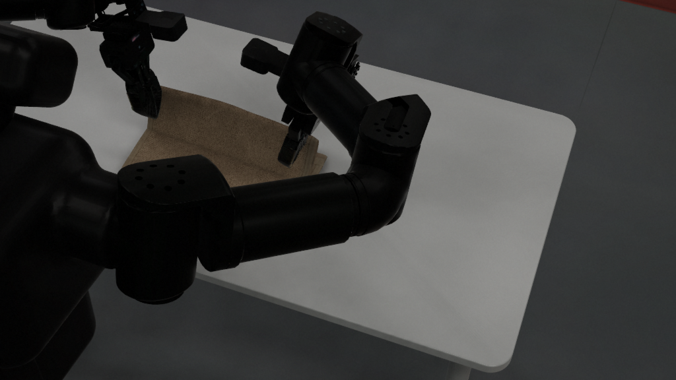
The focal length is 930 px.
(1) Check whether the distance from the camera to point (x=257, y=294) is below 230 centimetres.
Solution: Yes
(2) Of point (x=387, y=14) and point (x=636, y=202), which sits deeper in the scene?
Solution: Point (x=387, y=14)
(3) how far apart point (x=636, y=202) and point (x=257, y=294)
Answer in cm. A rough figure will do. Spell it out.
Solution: One hundred fifty-four centimetres
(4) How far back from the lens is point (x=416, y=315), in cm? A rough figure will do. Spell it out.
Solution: One hundred fifty-four centimetres
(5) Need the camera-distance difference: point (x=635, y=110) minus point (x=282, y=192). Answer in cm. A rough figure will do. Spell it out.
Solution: One hundred ninety-four centimetres
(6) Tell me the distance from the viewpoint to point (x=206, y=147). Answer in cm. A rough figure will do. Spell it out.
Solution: One hundred seventy-two centimetres
